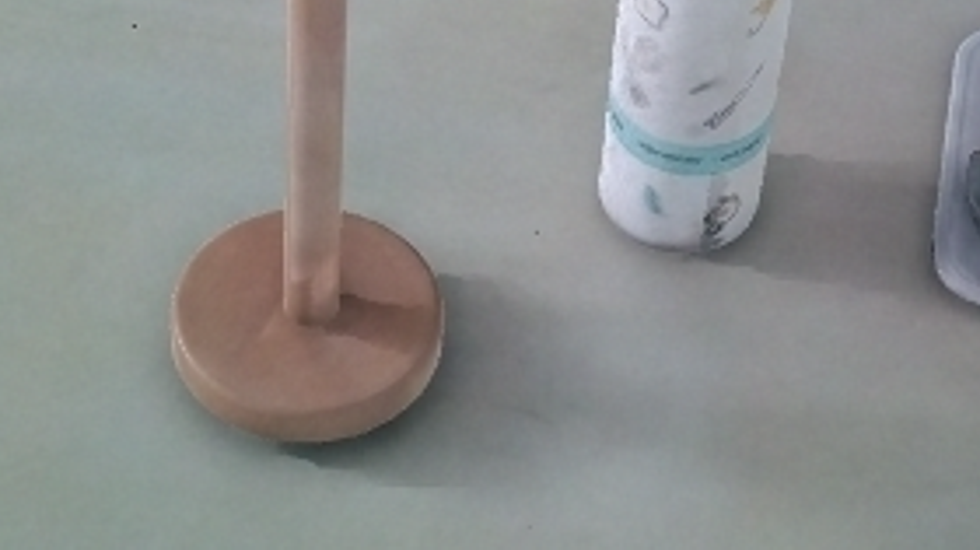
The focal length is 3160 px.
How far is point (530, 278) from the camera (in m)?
1.561
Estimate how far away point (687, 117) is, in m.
1.510
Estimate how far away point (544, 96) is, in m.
1.654
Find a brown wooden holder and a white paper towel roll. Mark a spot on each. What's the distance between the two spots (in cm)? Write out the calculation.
Brown wooden holder: pixel (355, 317), depth ≈ 149.5 cm
White paper towel roll: pixel (673, 75), depth ≈ 149.3 cm
Gap in the image plane ≈ 18.9 cm
Depth gap = 149.5 − 149.3 = 0.2 cm
Distance = √(gap in the image plane² + depth gap²) = √(18.9² + 0.2²) = 18.9 cm
